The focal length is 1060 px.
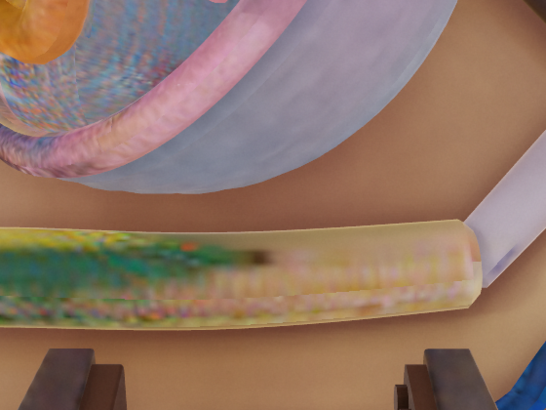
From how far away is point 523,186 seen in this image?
15.8 centimetres

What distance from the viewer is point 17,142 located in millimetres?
139

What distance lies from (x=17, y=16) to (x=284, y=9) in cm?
2.9

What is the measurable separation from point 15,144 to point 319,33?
4.5 cm

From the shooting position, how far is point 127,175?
0.433ft

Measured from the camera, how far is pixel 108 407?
95 millimetres

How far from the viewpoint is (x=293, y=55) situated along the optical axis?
118 mm

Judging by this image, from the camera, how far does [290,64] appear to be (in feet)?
0.392

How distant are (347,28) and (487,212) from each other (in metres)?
0.049

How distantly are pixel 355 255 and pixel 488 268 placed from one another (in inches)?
0.79

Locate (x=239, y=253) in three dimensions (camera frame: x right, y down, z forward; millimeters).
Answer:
(-5, 7, 150)

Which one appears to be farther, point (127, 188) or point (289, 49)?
point (127, 188)

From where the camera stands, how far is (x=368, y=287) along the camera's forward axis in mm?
149

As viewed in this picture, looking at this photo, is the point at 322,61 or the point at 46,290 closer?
the point at 322,61

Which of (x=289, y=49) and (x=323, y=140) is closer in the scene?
(x=289, y=49)

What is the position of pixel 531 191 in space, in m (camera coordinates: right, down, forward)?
(0.038, -0.002, 0.158)

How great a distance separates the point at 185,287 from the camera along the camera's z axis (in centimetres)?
14.9

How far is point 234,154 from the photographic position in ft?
0.428

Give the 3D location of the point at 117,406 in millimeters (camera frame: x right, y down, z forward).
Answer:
(-14, 19, 98)
